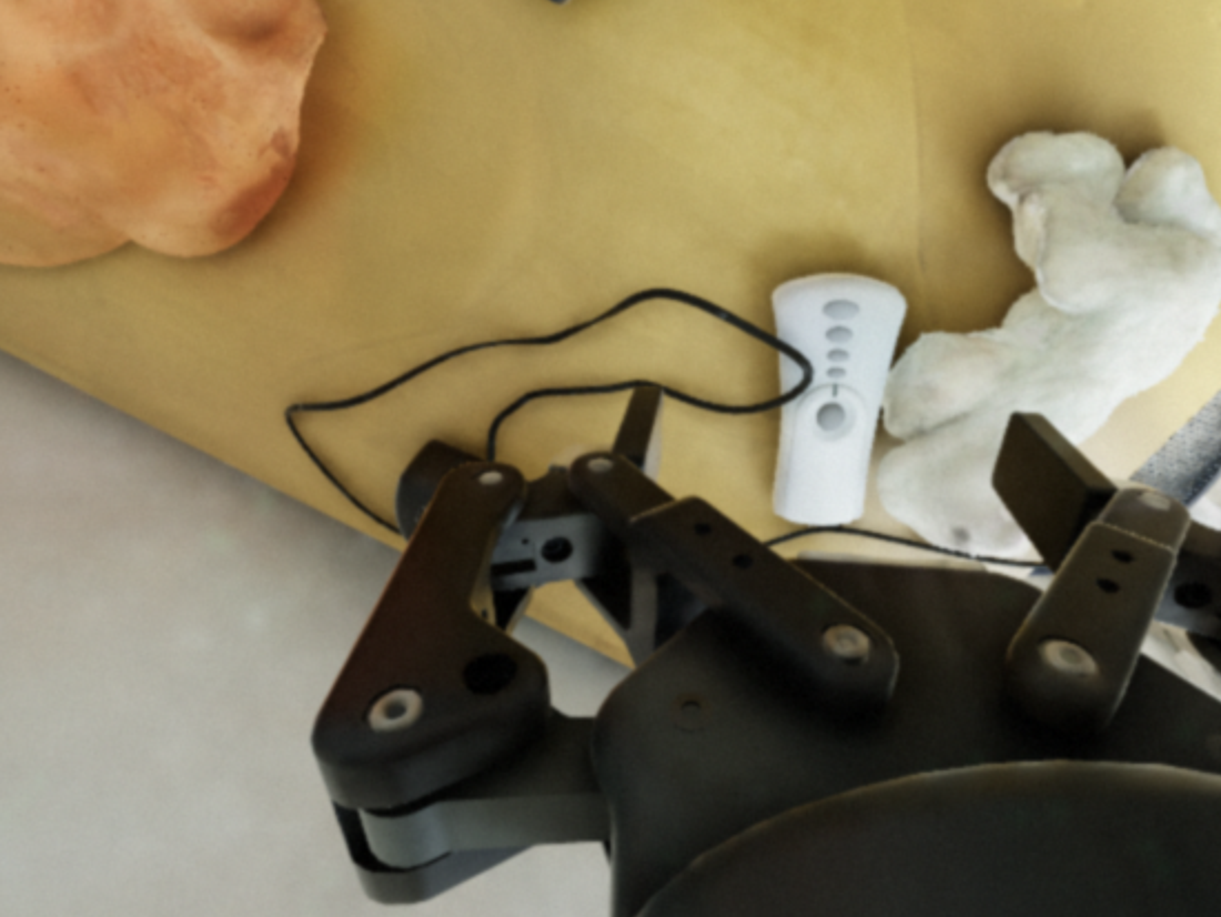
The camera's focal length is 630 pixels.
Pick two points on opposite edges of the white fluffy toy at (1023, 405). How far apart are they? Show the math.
Actual span: about 18.7 cm
Edges: (954, 550), (1147, 151)
Span in pixels = sqrt((1147 - 954)^2 + (550 - 151)^2) = 443 px
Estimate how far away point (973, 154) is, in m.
0.28
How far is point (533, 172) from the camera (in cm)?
30.3
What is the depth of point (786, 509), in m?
0.34
